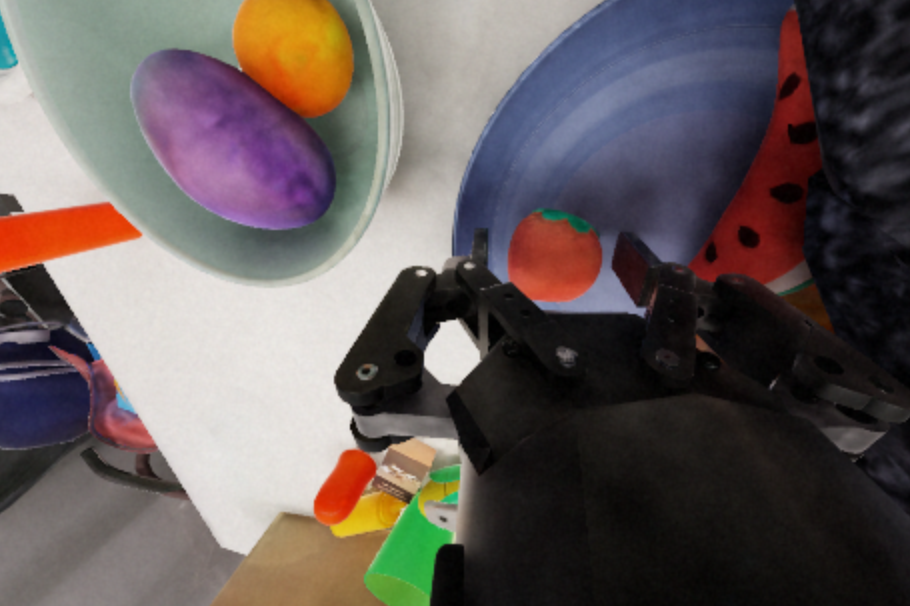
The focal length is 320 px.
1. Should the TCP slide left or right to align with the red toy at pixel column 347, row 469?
Left for the red toy at pixel column 347, row 469.
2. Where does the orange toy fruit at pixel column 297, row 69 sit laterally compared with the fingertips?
12.0 centimetres to the left, approximately.
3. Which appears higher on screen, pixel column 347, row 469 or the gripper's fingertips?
In the picture, the gripper's fingertips appear higher than pixel column 347, row 469.
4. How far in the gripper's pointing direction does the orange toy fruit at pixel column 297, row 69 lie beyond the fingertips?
Still 1.0 centimetres.
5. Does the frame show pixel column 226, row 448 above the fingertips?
No.
